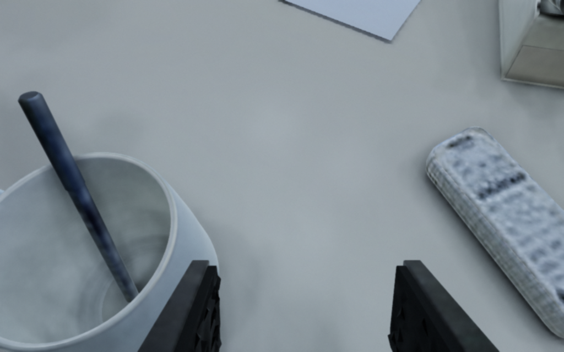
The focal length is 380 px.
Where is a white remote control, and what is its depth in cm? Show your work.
Position in the image: (533, 226)
Endpoints: (487, 251), (553, 199)
Size in the image = √((553 − 487)² + (251 − 199)²) = 84 px
Physical size ≈ 5.3 cm
Distance = focal length × physical size ÷ size in the image = 380 × 5.3 ÷ 84 = 24.0 cm
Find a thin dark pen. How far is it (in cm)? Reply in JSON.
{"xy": [75, 187], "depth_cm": 16.8}
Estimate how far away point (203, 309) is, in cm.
7.4
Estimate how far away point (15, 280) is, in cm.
17.6
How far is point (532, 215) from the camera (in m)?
0.234
